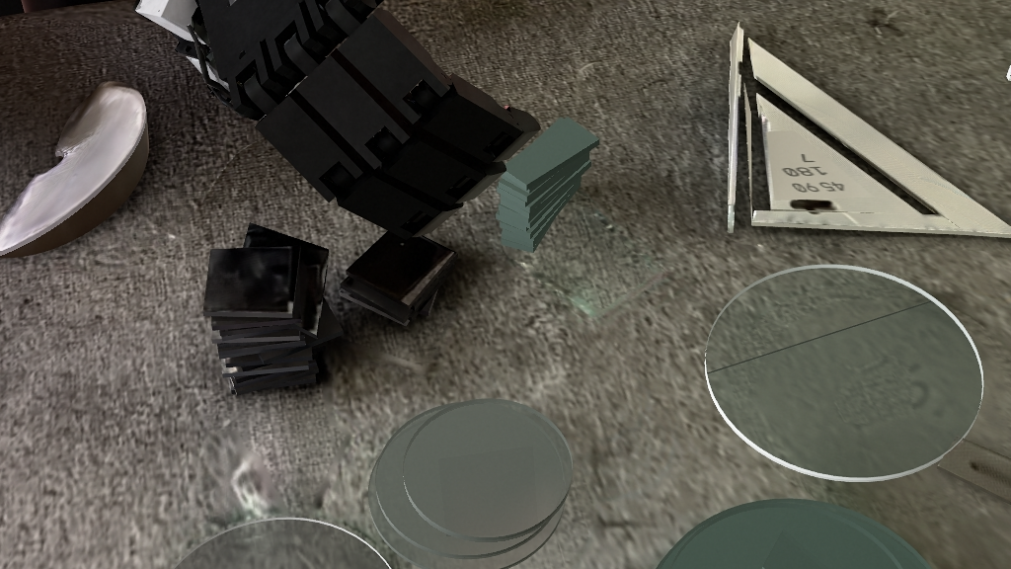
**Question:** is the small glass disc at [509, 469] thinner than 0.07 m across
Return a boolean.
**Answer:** false

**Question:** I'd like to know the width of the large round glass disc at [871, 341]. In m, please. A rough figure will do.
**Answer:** about 0.17 m

